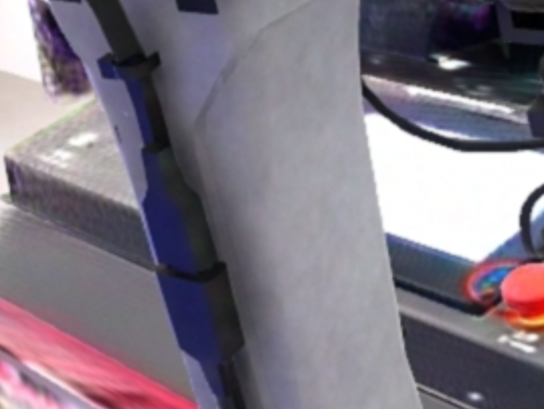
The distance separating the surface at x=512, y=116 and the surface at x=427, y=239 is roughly 6.9 inches.
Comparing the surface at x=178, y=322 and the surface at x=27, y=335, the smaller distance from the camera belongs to the surface at x=178, y=322.
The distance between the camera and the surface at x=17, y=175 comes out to 44.3 inches.
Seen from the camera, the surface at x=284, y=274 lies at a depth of 11.8 inches.
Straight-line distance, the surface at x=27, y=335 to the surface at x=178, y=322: 30.3 inches.
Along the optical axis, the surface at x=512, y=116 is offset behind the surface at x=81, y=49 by 25.2 inches.
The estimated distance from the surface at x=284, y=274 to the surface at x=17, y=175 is 33.8 inches.
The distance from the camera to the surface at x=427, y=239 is 31.8 inches.
